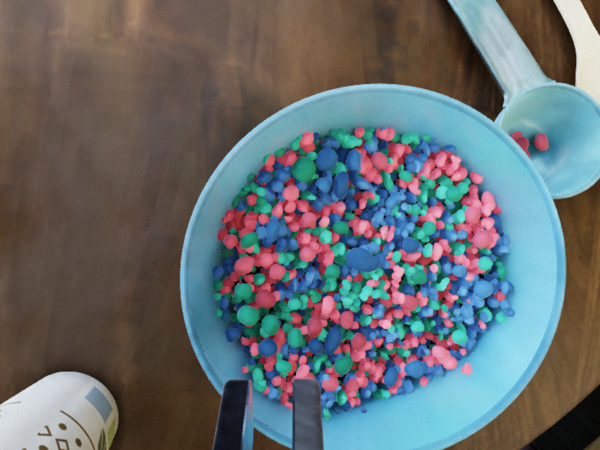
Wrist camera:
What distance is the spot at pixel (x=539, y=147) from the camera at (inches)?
10.5
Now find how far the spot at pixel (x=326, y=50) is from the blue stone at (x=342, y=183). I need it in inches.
3.7
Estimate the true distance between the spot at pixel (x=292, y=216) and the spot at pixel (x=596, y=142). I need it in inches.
6.8
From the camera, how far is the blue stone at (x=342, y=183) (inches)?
8.5
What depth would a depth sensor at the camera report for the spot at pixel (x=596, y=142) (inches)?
9.8
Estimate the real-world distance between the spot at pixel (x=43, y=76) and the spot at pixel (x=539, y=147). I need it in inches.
11.3
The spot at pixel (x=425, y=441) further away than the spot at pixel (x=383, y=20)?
no
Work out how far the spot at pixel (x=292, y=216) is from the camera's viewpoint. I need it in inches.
8.8
